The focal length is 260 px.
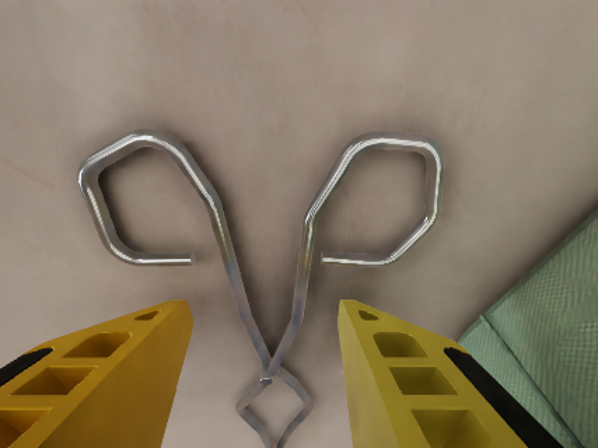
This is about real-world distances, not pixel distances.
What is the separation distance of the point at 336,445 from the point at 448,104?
23.5 cm

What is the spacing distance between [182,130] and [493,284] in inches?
5.17

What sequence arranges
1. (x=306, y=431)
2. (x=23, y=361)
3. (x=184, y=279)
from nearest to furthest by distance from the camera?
(x=23, y=361)
(x=184, y=279)
(x=306, y=431)

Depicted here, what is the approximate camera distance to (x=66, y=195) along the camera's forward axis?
82 mm

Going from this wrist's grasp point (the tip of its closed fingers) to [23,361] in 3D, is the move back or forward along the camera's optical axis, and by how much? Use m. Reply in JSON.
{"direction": "back", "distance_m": 0.036}

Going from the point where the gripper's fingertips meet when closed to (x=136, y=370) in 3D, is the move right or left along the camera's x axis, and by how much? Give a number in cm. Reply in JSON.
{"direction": "left", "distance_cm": 2.8}

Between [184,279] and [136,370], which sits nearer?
[136,370]

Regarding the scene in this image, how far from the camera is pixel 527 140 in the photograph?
7.9 cm

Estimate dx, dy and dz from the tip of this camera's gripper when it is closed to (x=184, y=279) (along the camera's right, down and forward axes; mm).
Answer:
(-32, -10, 6)

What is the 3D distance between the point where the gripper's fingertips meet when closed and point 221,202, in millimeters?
42

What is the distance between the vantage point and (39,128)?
2.81 inches

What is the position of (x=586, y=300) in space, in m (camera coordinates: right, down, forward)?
(0.091, 0.024, 0.084)

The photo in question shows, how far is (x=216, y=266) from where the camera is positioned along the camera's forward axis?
0.10 m

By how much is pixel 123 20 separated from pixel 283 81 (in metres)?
0.04

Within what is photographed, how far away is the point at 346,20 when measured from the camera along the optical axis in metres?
0.06

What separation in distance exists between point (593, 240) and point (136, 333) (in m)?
0.14

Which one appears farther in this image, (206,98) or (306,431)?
(306,431)

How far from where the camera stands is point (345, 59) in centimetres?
6.6

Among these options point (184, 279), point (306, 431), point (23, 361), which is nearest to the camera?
point (23, 361)

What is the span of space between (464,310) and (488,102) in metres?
0.09

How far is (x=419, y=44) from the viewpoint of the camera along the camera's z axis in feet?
0.21

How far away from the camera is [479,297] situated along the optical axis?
4.55 inches

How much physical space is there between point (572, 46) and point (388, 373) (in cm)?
9.2

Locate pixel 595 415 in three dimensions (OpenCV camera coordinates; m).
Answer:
(0.084, 0.054, 0.075)

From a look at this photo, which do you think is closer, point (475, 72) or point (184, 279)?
point (475, 72)

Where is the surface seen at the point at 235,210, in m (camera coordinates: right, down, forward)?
(-0.021, -0.004, 0.088)

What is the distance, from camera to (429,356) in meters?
0.06
